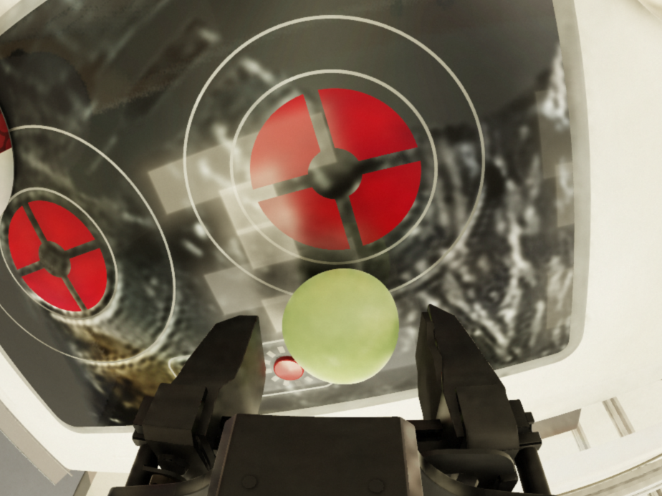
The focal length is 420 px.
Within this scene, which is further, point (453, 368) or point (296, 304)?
point (296, 304)

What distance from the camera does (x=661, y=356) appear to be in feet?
0.522

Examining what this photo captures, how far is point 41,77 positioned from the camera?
0.106m

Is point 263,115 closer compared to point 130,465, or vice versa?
point 263,115

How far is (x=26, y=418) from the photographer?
20.4cm

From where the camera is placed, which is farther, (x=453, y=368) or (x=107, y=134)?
(x=107, y=134)

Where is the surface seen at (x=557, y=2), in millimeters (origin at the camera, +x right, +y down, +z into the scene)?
(62, -70, 91)

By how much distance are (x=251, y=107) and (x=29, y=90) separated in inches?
3.13

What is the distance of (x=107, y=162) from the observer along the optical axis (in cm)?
12.0

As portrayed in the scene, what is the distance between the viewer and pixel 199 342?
15.4 cm

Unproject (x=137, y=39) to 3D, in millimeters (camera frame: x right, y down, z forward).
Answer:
(-56, -60, 102)

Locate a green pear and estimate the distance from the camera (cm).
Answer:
(341, 323), 10.8 cm

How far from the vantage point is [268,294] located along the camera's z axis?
14.2 centimetres

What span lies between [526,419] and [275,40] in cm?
11.6

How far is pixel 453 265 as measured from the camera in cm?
13.3

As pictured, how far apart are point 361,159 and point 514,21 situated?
0.060 meters

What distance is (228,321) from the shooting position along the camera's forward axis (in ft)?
0.388

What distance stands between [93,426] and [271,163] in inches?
7.20
